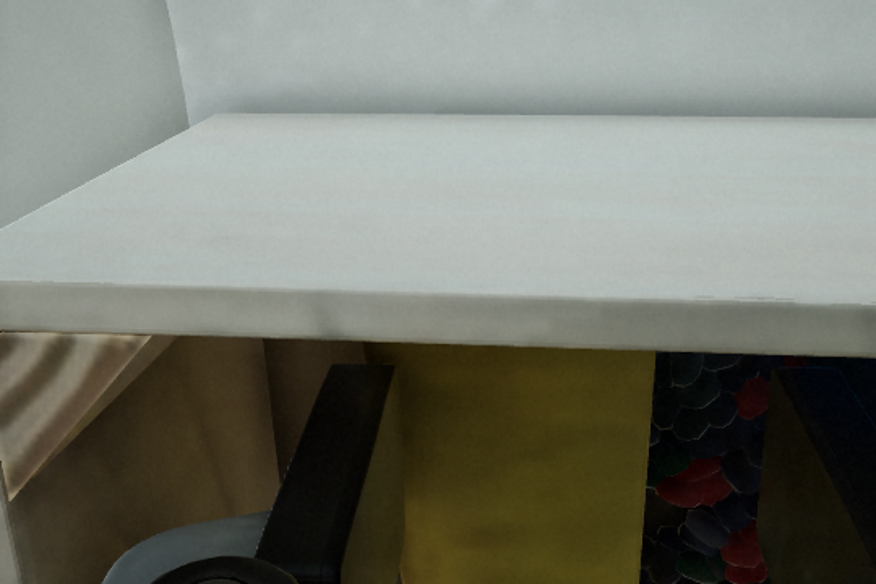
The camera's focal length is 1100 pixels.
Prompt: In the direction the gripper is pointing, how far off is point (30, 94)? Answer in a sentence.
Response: Point (30, 94) lies ahead of the gripper tips, along the gripper axis, by 3.5 centimeters.

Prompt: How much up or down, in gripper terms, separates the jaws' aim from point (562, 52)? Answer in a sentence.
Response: The vertical component of point (562, 52)'s offset from the gripper axis, in the wrist image, is 3.9 centimeters up.

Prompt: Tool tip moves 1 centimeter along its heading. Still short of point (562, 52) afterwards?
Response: Yes

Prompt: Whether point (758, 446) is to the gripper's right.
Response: Yes

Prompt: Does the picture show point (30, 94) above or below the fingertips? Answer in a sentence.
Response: In the picture, point (30, 94) is above the fingertips.

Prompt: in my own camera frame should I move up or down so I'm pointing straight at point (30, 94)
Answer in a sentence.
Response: Aiming the end effector at point (30, 94) requires, in the camera image, a move up.

